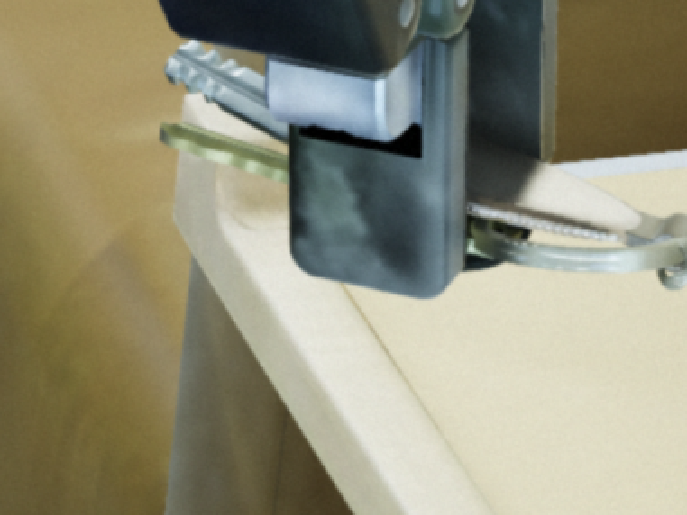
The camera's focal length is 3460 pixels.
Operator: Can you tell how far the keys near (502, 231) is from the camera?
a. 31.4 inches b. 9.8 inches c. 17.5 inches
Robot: c.
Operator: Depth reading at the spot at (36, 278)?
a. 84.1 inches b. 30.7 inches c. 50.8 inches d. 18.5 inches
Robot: c.
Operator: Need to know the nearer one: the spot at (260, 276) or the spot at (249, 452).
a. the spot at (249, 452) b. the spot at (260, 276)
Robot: b.
